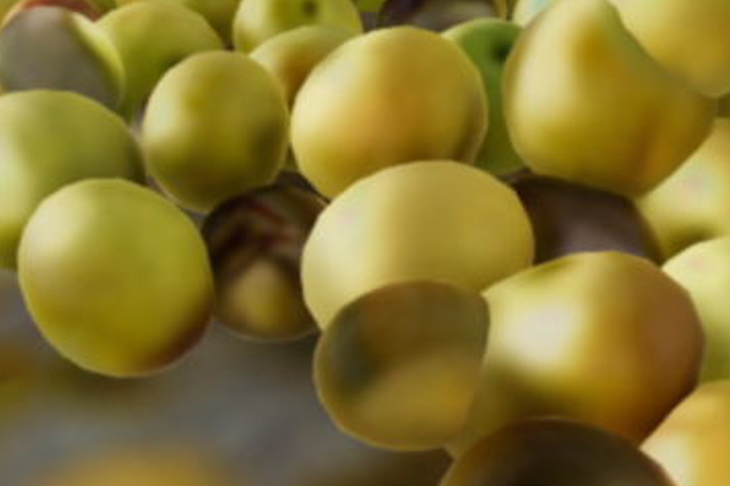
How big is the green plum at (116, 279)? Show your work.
Actual size: about 3.8 cm
Endpoints: (116, 178), (116, 376)
Size in the image = 376 - 178 = 198 px
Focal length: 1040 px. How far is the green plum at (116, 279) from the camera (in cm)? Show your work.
Depth = focal length * actual size / size in the image = 1040 * 3.8 / 198 = 20.0 cm
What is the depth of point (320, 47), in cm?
23.9
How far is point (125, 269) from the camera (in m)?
0.186
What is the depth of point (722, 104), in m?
0.210
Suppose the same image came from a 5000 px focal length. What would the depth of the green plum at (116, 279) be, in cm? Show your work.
Depth = focal length * actual size / size in the image = 5000 * 3.8 / 198 = 96.0 cm
